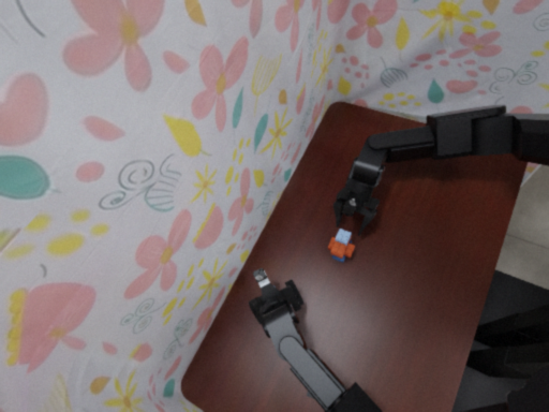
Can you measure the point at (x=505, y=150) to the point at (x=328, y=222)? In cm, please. 46.2 cm
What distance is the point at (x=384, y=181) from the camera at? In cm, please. 103.9 cm
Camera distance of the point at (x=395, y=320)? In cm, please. 88.0 cm
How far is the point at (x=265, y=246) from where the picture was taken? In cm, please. 102.6 cm
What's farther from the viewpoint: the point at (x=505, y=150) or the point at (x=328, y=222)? The point at (x=328, y=222)
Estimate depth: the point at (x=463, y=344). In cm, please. 83.0 cm
